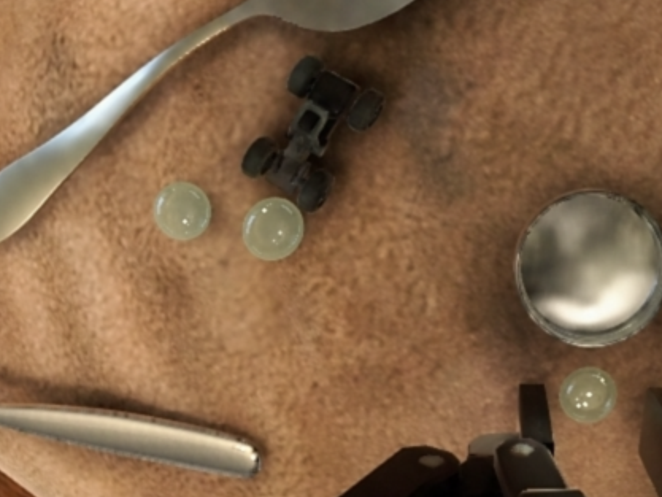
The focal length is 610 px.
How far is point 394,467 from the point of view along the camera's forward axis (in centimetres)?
10.9

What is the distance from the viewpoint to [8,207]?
0.649ft

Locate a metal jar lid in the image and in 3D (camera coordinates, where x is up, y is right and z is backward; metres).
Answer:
(604, 265), at (-0.004, 0.074, -0.155)

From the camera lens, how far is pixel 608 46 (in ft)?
0.49

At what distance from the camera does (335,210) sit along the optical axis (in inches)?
6.85

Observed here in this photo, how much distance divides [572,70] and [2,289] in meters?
0.21

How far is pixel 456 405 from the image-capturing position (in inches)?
6.83

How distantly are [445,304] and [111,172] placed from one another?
0.374ft

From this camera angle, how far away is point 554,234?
0.16m

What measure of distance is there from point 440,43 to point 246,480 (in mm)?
149

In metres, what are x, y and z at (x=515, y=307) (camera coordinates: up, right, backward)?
(-0.016, 0.051, -0.165)

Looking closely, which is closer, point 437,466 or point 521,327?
point 437,466

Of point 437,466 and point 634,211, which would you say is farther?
point 634,211

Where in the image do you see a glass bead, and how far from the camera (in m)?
(589, 400), 0.154 m

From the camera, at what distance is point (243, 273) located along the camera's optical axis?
0.18 meters

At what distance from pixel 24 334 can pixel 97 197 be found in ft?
0.20

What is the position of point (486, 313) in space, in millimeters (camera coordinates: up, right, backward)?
(-18, 44, -167)

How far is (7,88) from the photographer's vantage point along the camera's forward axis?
0.650 feet
